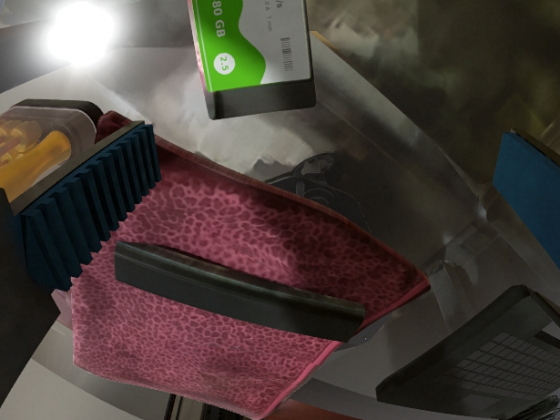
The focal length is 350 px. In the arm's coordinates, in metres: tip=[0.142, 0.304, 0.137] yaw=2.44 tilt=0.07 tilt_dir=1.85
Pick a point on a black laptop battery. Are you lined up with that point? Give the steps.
Black laptop battery: at (209, 291)
Going straight down, the gripper lands at: (317, 64)
Error right in the picture ≈ -0.083 m
Error up in the picture ≈ -0.159 m
Picture right, in the arm's axes = (cos(yaw), sin(yaw)) = (cos(2.44), sin(2.44)) = (-0.764, 0.645)
Picture up, in the arm's axes = (-sin(yaw), cos(yaw)) = (-0.645, -0.764)
Move = error right × picture right + error up × picture up = -0.083 × (-0.764, 0.645) + (-0.159) × (-0.645, -0.764) = (0.166, 0.068) m
Goal = tip + move = (0.142, 0.304) + (0.166, 0.068) = (0.308, 0.372) m
Distance to move = √(0.166² + 0.068²) = 0.179 m
Lined up (within 0.02 m)? 0.179 ≥ 0.02, so no
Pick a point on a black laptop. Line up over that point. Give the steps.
Black laptop: at (507, 356)
Going straight down, the gripper lands at: (317, 64)
Error right in the picture ≈ 0.224 m
Error up in the picture ≈ -0.306 m
Picture right, in the arm's axes = (cos(yaw), sin(yaw)) = (cos(2.44), sin(2.44)) = (-0.764, 0.645)
Picture up, in the arm's axes = (-sin(yaw), cos(yaw)) = (-0.645, -0.764)
Move = error right × picture right + error up × picture up = 0.224 × (-0.764, 0.645) + (-0.306) × (-0.645, -0.764) = (0.026, 0.378) m
Goal = tip + move = (0.142, 0.304) + (0.026, 0.378) = (0.168, 0.682) m
Distance to move = √(0.026² + 0.378²) = 0.379 m
Lined up before the move (within 0.02 m)? 0.379 ≥ 0.02, so no
